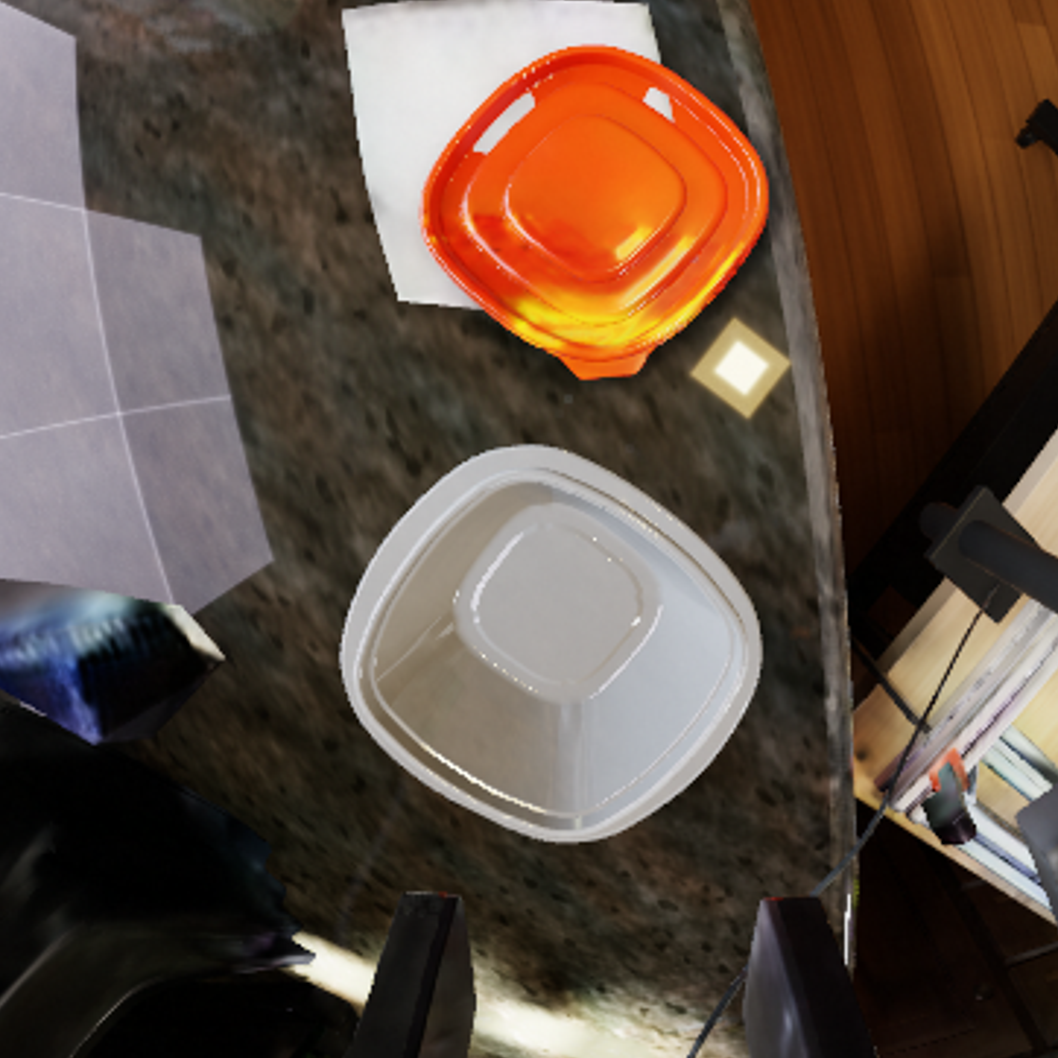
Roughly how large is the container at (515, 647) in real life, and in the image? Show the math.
Actual size: about 17.5 cm
Edges: (386, 539), (712, 756)
Apparent size = sqrt((712 - 386)^2 + (756 - 539)^2) = 392 px
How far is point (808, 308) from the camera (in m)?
0.340
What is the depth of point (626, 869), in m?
0.458
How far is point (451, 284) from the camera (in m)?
0.327
